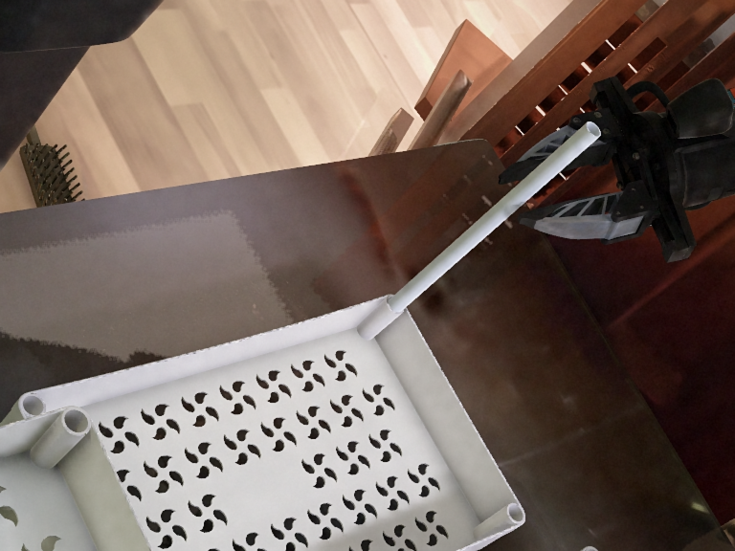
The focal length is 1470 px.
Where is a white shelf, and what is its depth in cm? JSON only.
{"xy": [279, 493], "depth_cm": 102.8}
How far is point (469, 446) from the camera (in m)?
1.118
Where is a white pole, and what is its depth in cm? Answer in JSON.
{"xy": [588, 134], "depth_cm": 98.0}
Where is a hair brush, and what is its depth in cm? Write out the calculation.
Pixel: (45, 157)
Opposite edges: (25, 172), (62, 160)
Span in pixels = sqrt((62 - 25)^2 + (172 - 160)^2) = 39 px
Physical span ≈ 5.3 cm
Depth = focal length * physical span / span in pixels = 1470 * 5.3 / 39 = 199.8 cm
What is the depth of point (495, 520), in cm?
109.4
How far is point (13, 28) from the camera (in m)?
0.898
